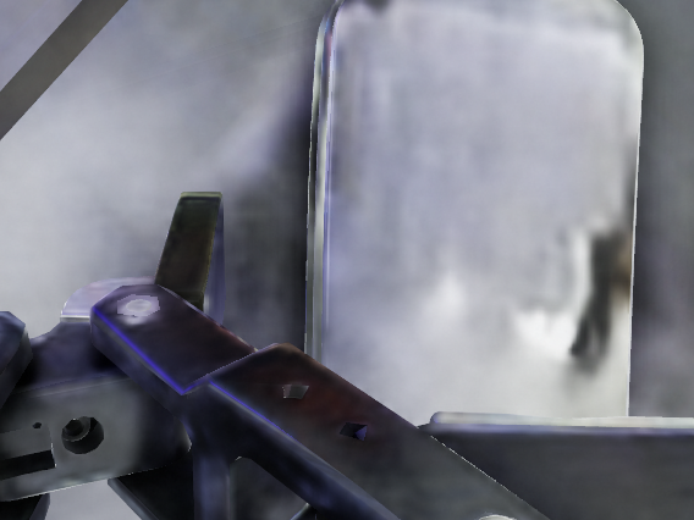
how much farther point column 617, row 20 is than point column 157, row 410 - 5 cm.
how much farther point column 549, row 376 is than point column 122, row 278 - 4 cm.
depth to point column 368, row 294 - 17 cm.
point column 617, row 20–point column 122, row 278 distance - 10 cm.
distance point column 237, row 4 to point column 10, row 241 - 6 cm.
